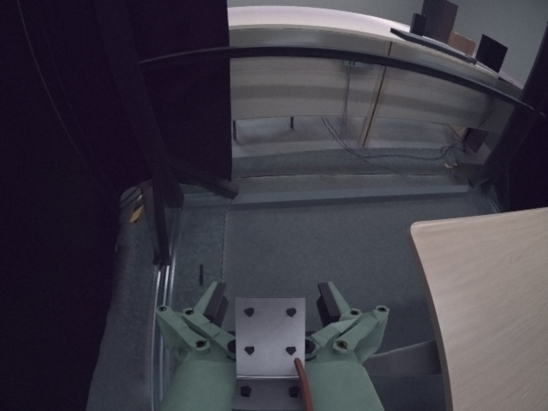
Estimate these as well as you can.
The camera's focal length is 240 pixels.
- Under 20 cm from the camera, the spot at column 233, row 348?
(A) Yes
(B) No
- (A)
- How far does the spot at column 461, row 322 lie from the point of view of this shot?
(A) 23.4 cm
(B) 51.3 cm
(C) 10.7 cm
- (A)
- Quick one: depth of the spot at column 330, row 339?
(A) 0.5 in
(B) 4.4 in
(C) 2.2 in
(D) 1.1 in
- (B)
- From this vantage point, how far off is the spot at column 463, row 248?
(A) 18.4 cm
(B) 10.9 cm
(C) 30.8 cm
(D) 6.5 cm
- (C)
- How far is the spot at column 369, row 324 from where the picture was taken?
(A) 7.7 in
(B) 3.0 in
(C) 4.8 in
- (C)
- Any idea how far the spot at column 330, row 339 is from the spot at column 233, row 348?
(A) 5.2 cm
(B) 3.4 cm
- (A)
